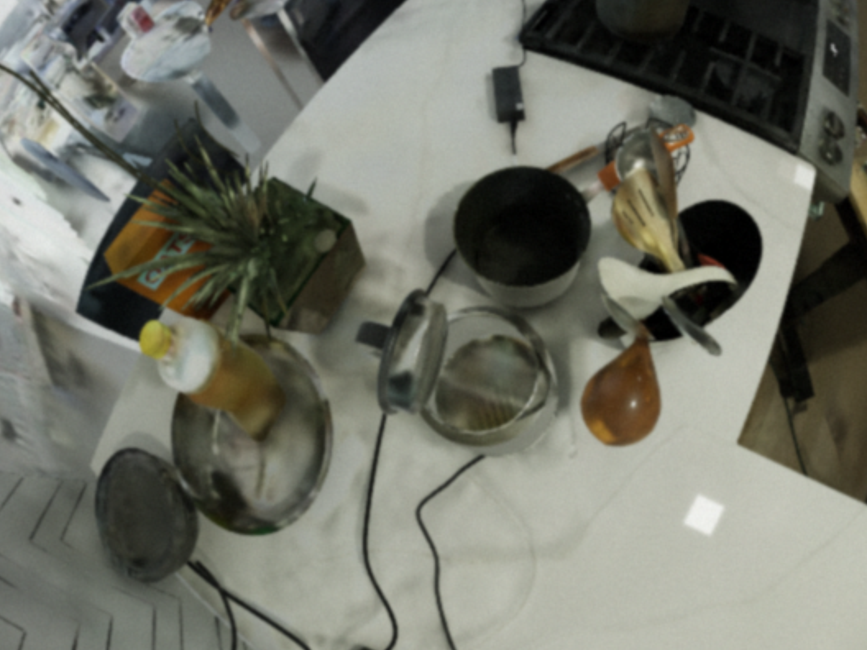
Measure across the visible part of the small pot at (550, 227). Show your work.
True span ≈ 17.0 cm
Edges: (453, 240), (590, 231)
Span in the image = sqrt((590 - 453)^2 + (240 - 231)^2) = 137 px
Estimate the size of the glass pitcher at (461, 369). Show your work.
True span ≈ 21.1 cm
Edges: (361, 324), (556, 411)
Span in the image = sqrt((556 - 361)^2 + (411 - 324)^2) = 214 px
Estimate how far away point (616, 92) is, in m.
0.764
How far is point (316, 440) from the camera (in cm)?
58.5
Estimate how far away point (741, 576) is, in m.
0.490
